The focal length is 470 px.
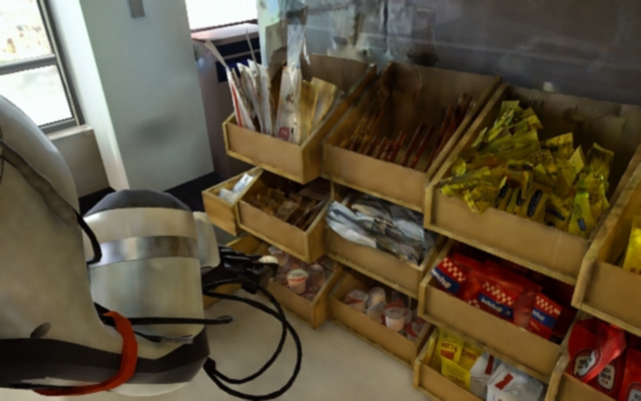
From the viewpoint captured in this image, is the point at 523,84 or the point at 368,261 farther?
the point at 368,261

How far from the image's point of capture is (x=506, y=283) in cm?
52.9

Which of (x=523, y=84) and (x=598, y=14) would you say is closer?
(x=598, y=14)

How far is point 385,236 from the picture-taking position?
60.5 centimetres

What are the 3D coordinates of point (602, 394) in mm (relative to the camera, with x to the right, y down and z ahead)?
(248, 170, 417)

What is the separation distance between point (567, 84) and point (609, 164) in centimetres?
16.9

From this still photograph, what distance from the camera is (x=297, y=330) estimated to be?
75.2 centimetres

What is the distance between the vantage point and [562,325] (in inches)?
20.37

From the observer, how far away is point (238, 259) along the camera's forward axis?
637 millimetres

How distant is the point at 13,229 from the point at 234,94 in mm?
480

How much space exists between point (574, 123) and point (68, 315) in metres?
0.509

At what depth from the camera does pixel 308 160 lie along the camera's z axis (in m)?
0.614

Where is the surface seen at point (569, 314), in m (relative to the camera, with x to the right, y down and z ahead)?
(0.267, 0.122, 0.509)

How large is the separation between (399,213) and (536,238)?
223 mm

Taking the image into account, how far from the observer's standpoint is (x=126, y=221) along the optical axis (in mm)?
404

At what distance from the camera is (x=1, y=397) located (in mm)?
664

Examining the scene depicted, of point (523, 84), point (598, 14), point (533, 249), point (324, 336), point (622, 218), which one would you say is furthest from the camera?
point (324, 336)
